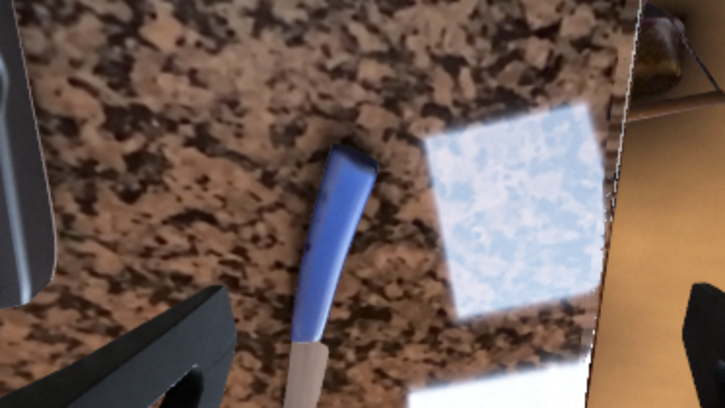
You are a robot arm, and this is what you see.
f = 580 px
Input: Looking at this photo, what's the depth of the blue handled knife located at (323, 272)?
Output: about 26.5 cm
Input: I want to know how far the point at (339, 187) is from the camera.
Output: about 23.8 cm
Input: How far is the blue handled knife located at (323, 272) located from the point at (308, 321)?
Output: about 3.1 cm
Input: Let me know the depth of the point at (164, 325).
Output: about 10.0 cm
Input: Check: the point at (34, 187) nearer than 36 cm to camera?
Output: yep
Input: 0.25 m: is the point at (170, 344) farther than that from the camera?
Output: nope
